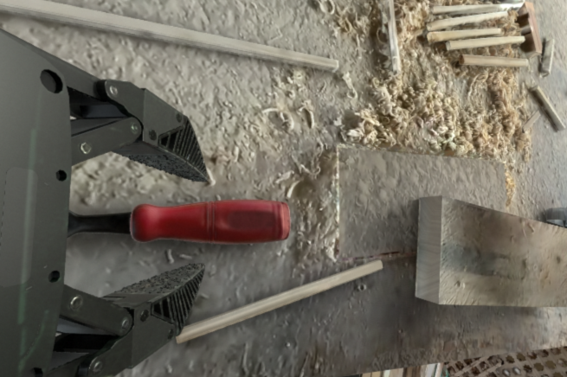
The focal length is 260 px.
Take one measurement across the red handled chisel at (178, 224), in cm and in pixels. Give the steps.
Physical span ≈ 2.6 cm
Edges: (178, 205), (178, 240)
Span in the image = 240 - 205 = 35 px
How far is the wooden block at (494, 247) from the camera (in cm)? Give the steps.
Physical span ≈ 11.9 cm
Edges: (492, 305), (496, 210)
Span in the image = √((496 - 492)² + (305 - 210)²) = 95 px
Distance from the camera = focal length · physical span / span in the image = 260 · 11.9 / 95 = 32.6 cm
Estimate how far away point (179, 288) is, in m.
0.142
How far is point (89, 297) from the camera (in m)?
0.088
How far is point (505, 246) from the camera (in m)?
0.342
